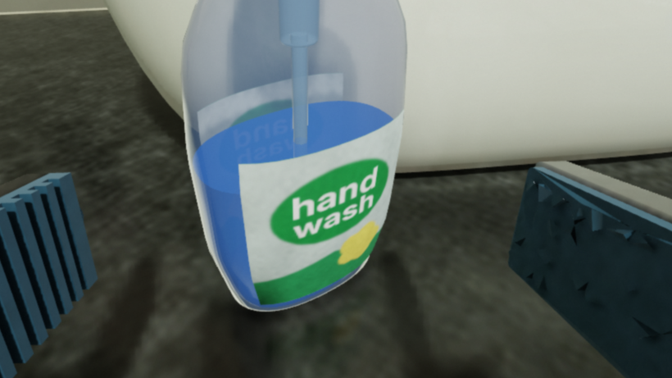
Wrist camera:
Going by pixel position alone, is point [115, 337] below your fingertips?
yes
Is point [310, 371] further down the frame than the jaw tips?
yes
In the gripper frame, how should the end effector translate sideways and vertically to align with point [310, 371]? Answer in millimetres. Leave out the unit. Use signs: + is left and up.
(-5, -65)
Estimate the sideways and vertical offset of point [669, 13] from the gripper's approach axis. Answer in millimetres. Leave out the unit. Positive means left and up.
(-125, 45)
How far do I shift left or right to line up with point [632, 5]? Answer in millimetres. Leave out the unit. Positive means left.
-110
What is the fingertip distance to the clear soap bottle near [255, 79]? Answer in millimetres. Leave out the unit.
31
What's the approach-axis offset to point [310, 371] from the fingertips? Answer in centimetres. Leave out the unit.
2.4
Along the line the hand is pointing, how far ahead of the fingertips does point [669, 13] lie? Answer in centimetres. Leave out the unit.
6.8
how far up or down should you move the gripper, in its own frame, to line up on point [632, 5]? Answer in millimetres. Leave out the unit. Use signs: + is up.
47
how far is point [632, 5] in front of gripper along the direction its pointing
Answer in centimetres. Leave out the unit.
6.5
